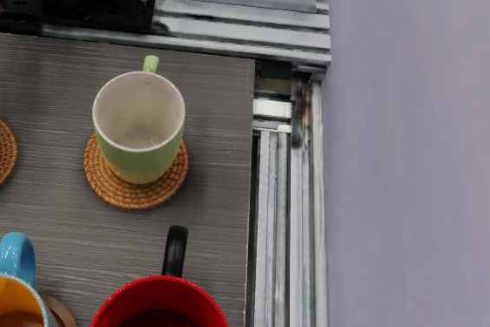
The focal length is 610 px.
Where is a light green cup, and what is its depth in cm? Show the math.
Position in the image: (137, 104)
Edges: (112, 78), (168, 168)
Span in pixels = √((168 - 112)² + (168 - 78)²) = 106 px
Actual span ≈ 9.9 cm
Distance from the camera = focal length × actual span / span in pixels = 610 × 9.9 / 106 = 57.0 cm
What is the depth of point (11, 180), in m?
0.61
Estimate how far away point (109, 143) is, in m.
0.52
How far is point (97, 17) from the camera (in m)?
0.70
